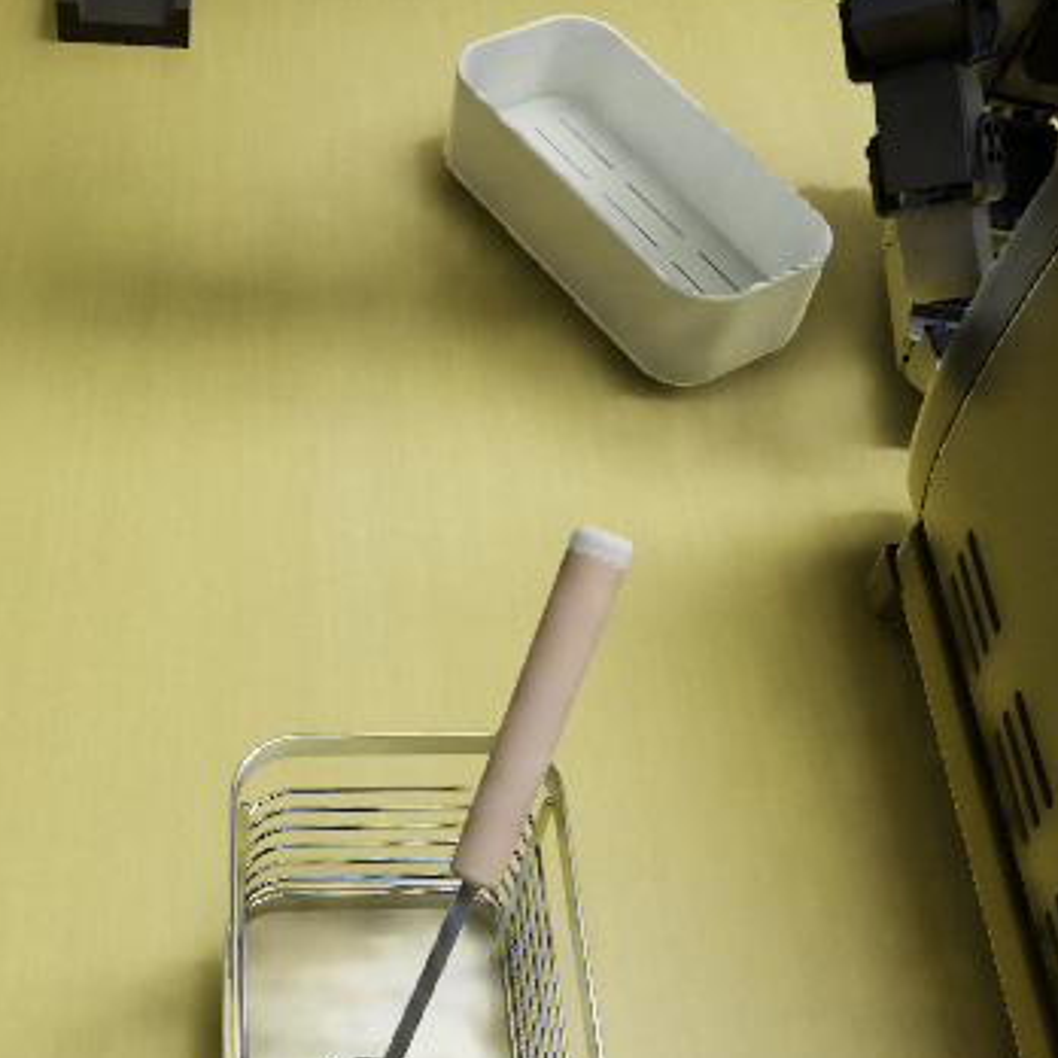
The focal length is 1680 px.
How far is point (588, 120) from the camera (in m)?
0.69
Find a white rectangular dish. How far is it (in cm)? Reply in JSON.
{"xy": [685, 244], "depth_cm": 64.4}
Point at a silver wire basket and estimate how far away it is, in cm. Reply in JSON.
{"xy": [287, 989], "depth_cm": 44.7}
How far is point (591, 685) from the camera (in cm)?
52.8
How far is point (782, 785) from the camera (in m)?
0.51
